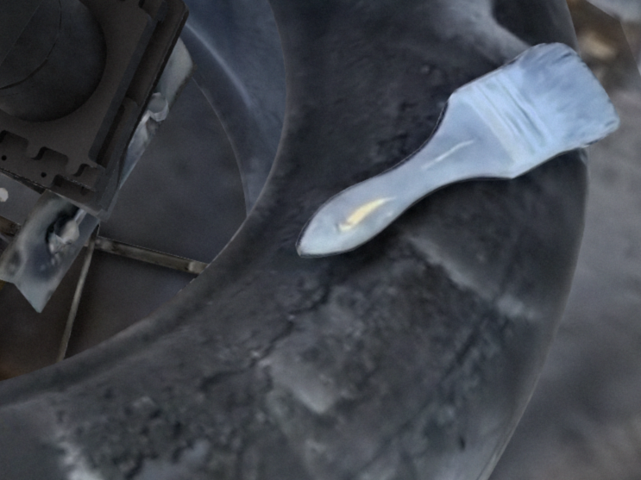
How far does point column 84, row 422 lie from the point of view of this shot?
Maybe 791 millimetres.
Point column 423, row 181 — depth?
Looks like 855 millimetres.
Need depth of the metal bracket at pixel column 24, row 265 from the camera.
Around 887 millimetres.
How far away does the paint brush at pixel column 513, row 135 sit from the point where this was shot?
It's roughly 877 millimetres from the lens.
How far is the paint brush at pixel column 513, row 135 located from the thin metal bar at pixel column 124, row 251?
Close to 300 millimetres.
